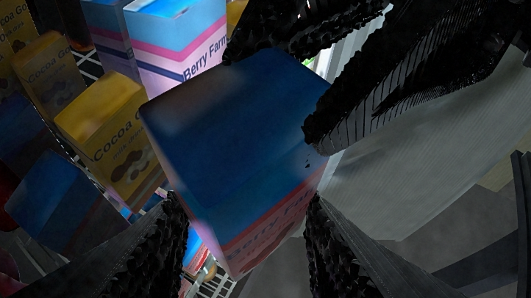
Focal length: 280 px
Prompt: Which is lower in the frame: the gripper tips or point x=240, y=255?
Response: Point x=240, y=255

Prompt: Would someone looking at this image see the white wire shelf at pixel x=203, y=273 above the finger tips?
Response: No

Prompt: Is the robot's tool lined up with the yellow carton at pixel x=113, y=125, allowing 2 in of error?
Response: No

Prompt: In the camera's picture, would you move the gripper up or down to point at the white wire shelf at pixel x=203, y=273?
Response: Down

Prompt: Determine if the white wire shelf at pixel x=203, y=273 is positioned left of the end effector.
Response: Yes

